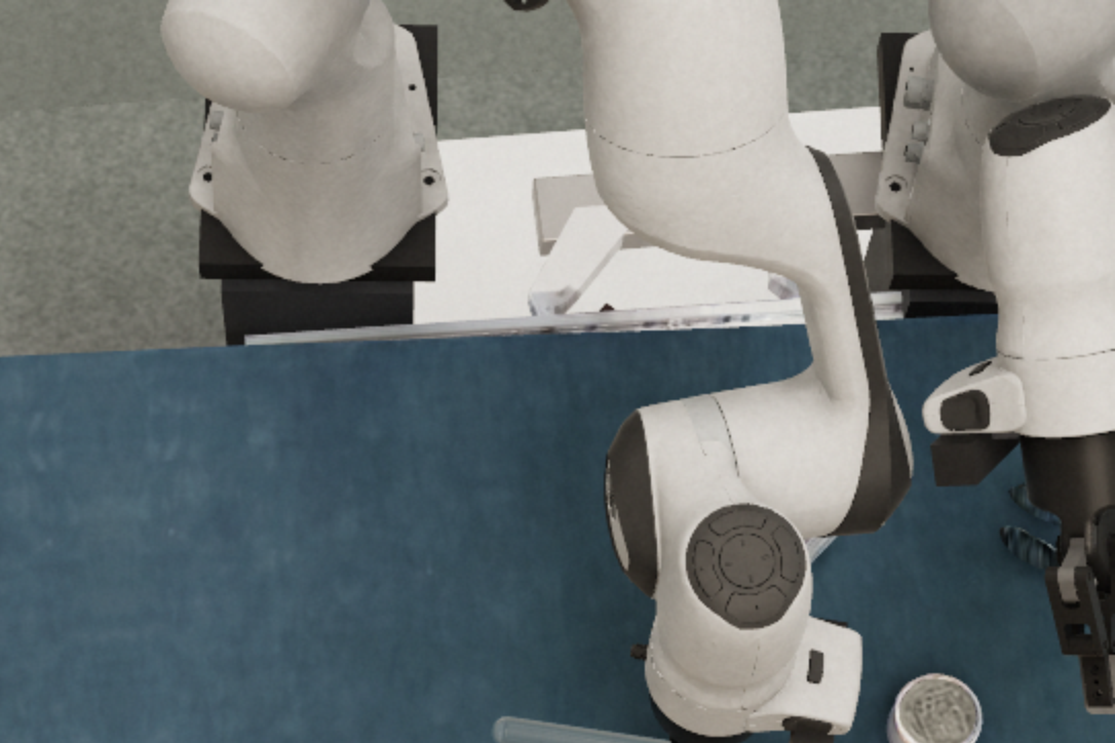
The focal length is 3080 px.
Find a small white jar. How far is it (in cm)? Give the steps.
Pixel: (937, 713)
Endpoints: (895, 700), (974, 740)
Size in pixels = √((974 - 895)² + (740 - 700)²) = 89 px
Physical size ≈ 6.0 cm
Depth = focal length × physical size / size in pixels = 3080 × 6.0 / 89 = 207.6 cm
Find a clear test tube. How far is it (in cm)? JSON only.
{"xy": [536, 731], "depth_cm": 205.4}
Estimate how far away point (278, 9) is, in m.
1.854
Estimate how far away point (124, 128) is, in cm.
312.3
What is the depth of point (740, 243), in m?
1.681
